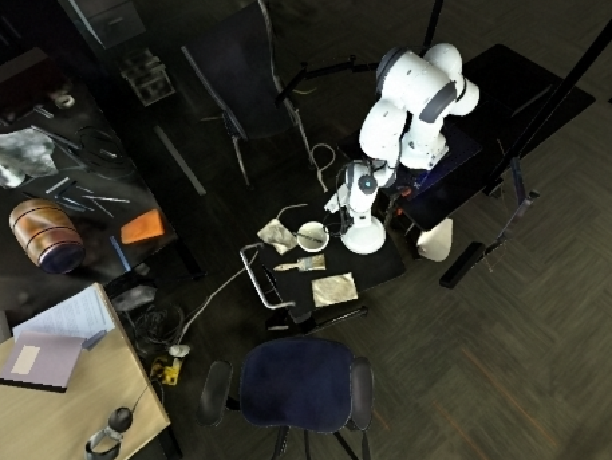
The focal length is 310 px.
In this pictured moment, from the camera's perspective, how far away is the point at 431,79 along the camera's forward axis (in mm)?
729

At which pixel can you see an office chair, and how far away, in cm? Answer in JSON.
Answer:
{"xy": [320, 376], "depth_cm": 128.2}

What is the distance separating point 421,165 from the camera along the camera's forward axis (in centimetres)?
129.3

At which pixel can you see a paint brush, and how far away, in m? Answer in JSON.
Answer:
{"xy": [319, 264], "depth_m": 1.268}

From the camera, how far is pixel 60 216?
4.816 feet

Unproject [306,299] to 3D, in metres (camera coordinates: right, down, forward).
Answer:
(0.002, 0.275, 1.222)

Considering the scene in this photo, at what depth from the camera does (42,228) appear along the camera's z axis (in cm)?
136.8

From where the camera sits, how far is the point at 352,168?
109.4 cm

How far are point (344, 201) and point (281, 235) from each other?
323mm

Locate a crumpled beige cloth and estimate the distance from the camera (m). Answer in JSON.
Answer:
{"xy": [272, 230], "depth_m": 1.359}

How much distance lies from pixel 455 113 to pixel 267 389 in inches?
49.49

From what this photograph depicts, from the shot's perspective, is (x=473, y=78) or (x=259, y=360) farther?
(x=473, y=78)

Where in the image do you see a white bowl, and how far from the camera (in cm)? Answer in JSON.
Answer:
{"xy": [314, 227], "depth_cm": 132.2}

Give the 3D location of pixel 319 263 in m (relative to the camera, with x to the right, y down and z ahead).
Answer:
(0.057, 0.138, 1.271)

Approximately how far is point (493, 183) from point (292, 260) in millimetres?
910

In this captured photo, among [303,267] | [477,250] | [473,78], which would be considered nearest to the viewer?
[477,250]

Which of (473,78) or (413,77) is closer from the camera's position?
(413,77)

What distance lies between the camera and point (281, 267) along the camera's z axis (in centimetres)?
127.9

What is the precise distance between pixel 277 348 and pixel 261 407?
8.94 inches

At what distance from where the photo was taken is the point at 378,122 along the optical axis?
79.4 cm

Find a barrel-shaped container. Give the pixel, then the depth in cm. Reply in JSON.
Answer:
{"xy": [47, 240], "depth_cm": 134.1}

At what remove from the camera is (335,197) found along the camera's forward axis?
3.956ft
